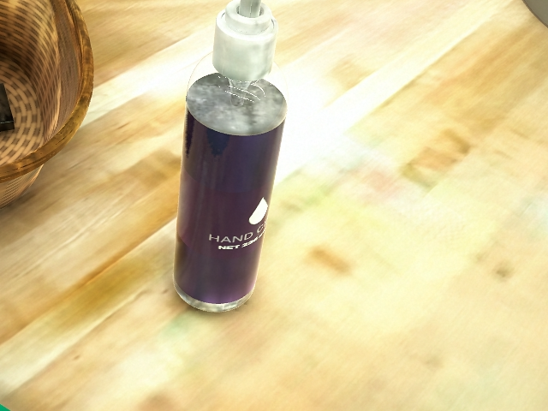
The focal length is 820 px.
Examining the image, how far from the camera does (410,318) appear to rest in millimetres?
482

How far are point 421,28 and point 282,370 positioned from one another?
38.9cm

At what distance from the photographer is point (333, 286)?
0.49 metres

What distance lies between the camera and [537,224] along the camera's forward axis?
1.827 feet

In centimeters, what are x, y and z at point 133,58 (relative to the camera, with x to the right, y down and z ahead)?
(-10.8, -11.2, 62.9)

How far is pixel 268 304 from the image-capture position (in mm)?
475

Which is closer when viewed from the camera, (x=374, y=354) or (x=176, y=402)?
(x=176, y=402)

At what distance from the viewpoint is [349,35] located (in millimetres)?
696

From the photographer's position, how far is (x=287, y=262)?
1.642 ft

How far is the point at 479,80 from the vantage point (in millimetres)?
675

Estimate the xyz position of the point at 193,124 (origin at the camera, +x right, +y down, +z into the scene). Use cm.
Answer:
(-3.7, -3.7, 38.0)

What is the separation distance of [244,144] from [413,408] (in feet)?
0.57

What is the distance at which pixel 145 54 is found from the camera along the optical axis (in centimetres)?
63.5

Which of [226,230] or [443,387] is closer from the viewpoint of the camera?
[226,230]

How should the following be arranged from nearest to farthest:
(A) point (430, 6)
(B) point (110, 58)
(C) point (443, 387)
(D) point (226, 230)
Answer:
(D) point (226, 230) → (C) point (443, 387) → (B) point (110, 58) → (A) point (430, 6)

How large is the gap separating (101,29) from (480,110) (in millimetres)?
305

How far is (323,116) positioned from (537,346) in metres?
0.23
